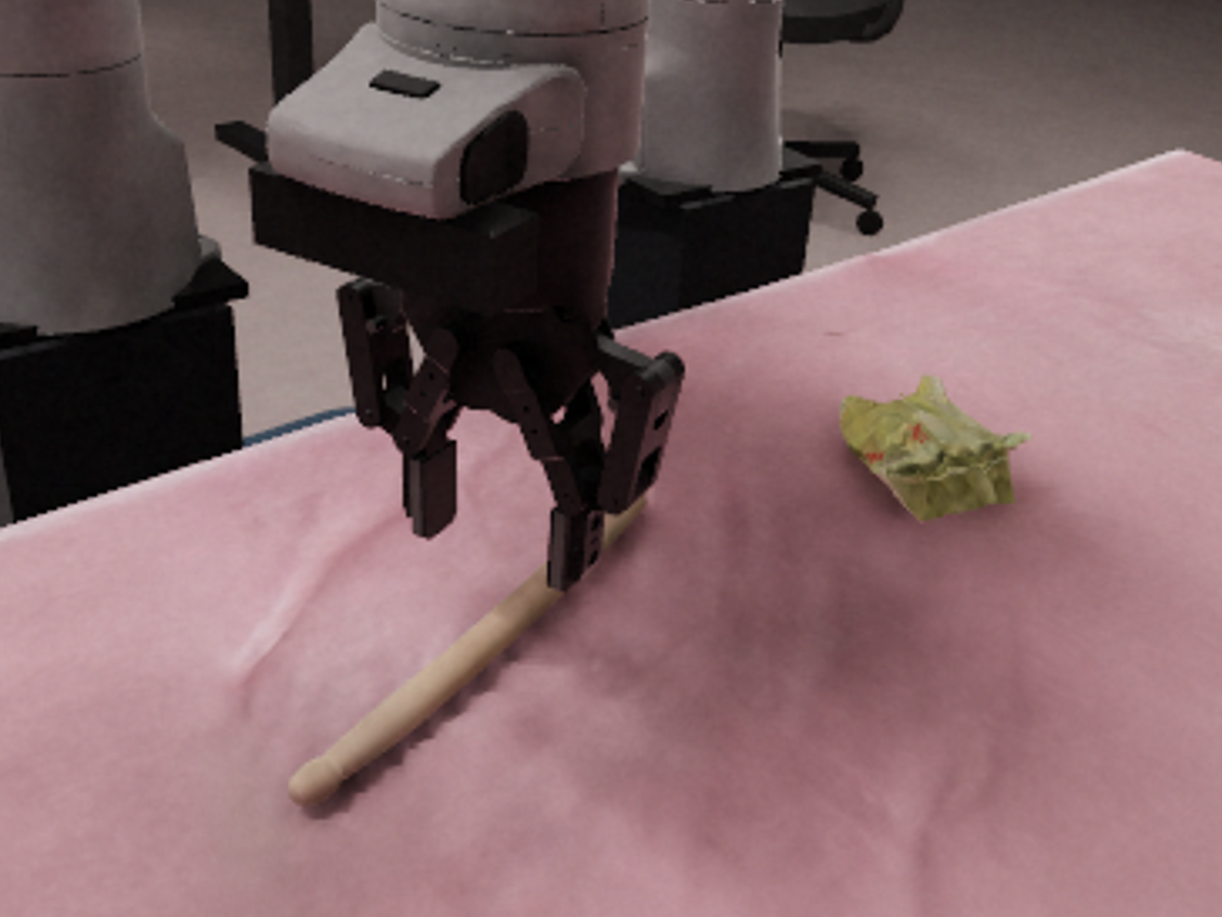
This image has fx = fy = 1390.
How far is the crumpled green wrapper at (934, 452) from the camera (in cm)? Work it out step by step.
Real span ≈ 10.8 cm
Edges: (846, 396), (1013, 502)
Apparent span = sqrt((1013 - 846)^2 + (502 - 396)^2) = 198 px
Distance from the camera = focal length * real span / apparent span = 1390 * 10.8 / 198 = 75.8 cm
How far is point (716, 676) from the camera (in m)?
0.570
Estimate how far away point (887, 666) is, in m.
0.586
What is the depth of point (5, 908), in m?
0.439
